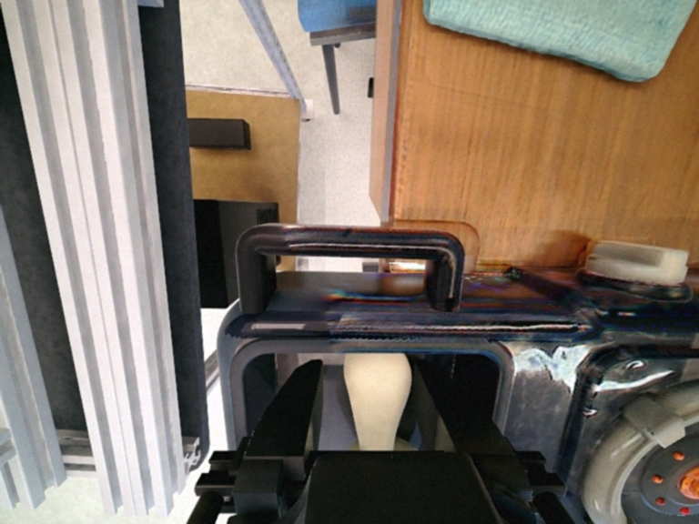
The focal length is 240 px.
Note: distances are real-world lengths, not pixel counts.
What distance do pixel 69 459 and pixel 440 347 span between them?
27.0cm

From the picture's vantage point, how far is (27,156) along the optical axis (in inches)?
5.78

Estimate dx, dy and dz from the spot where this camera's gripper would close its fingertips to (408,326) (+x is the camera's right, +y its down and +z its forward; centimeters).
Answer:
(1.2, -3.2, -2.8)

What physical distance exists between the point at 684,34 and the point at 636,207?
0.071 m

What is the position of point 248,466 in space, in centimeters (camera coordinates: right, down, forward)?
(-2.6, 5.3, 6.3)

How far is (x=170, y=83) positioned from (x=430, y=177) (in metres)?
0.154

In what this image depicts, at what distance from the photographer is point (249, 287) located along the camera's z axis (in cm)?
8.2

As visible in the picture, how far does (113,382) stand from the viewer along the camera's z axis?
136 mm

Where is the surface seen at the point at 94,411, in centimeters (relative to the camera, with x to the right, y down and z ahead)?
(-14.6, 8.6, 14.0)

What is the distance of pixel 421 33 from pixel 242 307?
131mm

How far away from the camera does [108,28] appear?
101mm

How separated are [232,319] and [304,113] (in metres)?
0.718

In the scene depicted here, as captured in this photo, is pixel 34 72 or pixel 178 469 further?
pixel 178 469

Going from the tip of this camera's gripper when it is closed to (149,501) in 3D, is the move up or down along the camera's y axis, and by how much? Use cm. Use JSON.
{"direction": "down", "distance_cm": 10.3}

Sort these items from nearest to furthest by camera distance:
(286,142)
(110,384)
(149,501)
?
(110,384), (149,501), (286,142)

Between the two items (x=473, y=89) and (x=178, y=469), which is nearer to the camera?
(x=473, y=89)

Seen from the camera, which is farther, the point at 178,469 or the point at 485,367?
the point at 178,469

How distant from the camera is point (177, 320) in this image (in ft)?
0.561

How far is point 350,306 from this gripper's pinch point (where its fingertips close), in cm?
4.7

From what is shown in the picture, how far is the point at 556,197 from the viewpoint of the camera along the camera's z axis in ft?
0.384

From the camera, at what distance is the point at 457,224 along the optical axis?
0.120m

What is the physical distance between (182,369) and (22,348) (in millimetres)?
85

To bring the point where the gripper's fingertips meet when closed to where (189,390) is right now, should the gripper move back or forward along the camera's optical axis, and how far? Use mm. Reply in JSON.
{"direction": "forward", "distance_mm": 71}

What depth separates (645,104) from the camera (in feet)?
0.355

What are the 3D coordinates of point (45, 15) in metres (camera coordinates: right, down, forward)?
(-0.121, -0.099, 0.098)

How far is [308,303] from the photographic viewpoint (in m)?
0.088

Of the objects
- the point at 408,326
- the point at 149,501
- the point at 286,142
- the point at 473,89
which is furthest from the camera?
the point at 286,142
